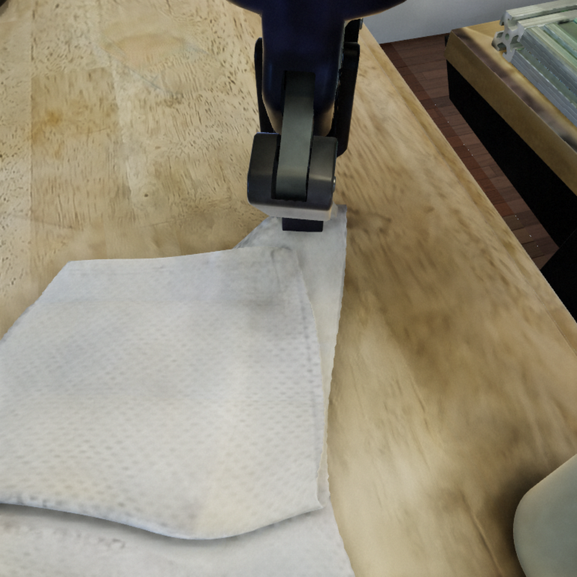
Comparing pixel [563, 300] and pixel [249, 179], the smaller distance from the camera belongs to pixel [249, 179].
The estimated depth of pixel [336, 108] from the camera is 7.5 inches.
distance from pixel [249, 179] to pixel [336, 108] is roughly 2.9 inches
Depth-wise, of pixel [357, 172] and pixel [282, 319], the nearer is pixel [282, 319].
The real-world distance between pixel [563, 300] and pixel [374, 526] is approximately 16.2 inches.
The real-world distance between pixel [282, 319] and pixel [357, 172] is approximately 5.7 inches.
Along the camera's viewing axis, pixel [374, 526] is 7.9 inches out.
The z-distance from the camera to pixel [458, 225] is 11.5 inches.
